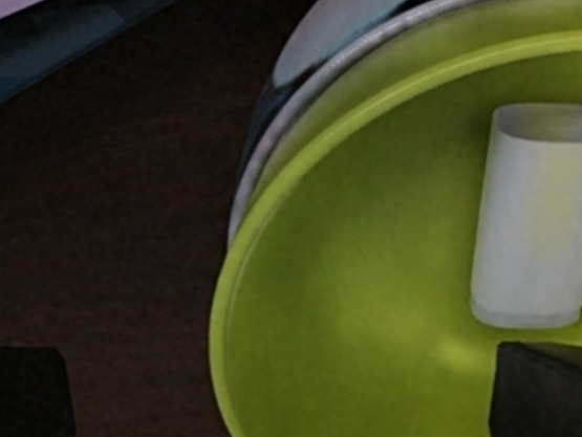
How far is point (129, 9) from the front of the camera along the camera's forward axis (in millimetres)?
194

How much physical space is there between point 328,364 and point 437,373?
2.7cm

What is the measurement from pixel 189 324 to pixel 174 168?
0.155ft

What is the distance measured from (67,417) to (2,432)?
16mm

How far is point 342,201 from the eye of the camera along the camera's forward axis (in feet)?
0.68

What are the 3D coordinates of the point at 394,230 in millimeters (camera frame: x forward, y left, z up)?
(215, -20, -2)

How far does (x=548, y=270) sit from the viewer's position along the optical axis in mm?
203

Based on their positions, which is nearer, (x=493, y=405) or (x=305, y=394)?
(x=493, y=405)

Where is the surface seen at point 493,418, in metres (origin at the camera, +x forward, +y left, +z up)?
(0.092, -0.017, -0.017)

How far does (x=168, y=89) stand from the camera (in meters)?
0.24

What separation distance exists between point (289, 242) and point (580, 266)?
5.5cm

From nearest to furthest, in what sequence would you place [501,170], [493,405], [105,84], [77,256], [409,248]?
[493,405]
[501,170]
[409,248]
[105,84]
[77,256]

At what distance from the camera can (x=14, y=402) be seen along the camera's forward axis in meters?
0.09

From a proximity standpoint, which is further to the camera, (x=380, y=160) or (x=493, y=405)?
(x=380, y=160)

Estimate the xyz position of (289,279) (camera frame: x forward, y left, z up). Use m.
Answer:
(0.203, 0.000, -0.011)

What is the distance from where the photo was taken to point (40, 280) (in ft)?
0.91

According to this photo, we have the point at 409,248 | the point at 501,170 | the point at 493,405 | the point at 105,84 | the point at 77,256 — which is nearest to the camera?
the point at 493,405

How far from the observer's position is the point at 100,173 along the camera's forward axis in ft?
0.84

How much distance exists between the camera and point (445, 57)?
0.14m

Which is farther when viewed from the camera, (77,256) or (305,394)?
(77,256)

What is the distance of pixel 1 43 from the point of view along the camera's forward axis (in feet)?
0.65

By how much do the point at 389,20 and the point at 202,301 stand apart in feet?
0.43

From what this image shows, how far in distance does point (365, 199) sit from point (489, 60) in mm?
71
